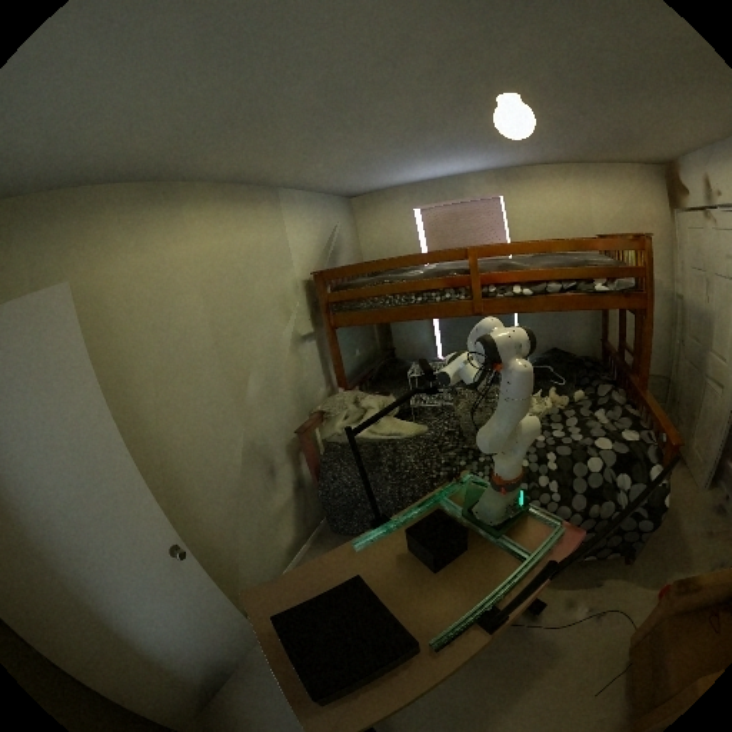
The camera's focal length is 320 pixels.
> Determine whether the dark speckled mound at (566, 371) or the spot at (425, 120) is closer to the camera.
a: the spot at (425, 120) b: the dark speckled mound at (566, 371)
a: the spot at (425, 120)
> Determine whether the spot at (513, 496) or the spot at (325, 626) is closer to the camera.
a: the spot at (325, 626) b: the spot at (513, 496)
a: the spot at (325, 626)
> Determine whether the spot at (639, 240) or the spot at (415, 698) is closer to the camera.
a: the spot at (639, 240) b: the spot at (415, 698)
b: the spot at (415, 698)
> What's the distance to the spot at (362, 415) from the camera position?
a: 4061 mm b: 8638 mm c: 897 mm d: 1909 mm
d: 1909 mm
> Find the depth of the spot at (342, 406).
a: 3881 mm b: 7504 mm c: 2007 mm
c: 2007 mm
